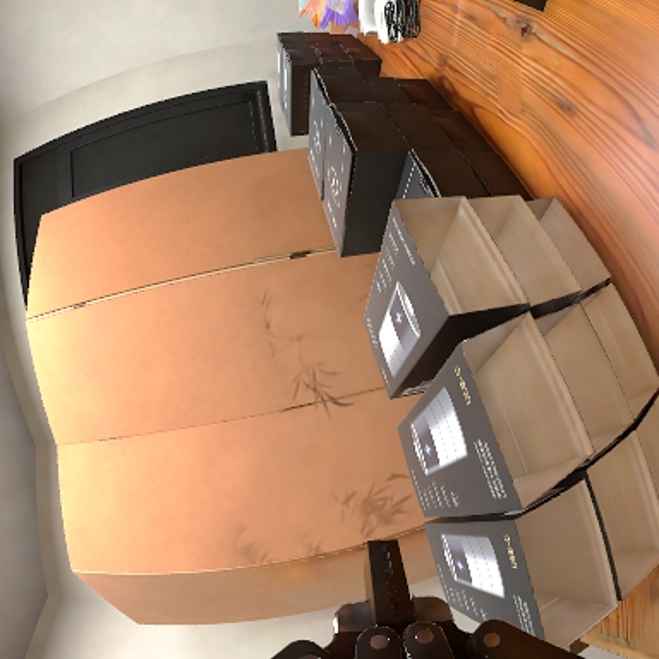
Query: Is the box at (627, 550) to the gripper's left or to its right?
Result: Right.
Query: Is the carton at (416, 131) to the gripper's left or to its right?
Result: Right.
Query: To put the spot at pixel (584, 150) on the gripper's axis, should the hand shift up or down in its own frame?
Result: Up.
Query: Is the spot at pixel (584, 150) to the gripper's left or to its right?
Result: Right.
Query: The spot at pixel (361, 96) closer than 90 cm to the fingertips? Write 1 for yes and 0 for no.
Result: 1
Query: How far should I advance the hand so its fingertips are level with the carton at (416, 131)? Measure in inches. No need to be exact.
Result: 11 in.
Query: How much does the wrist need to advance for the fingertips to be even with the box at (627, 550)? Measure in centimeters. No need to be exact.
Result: 3 cm.
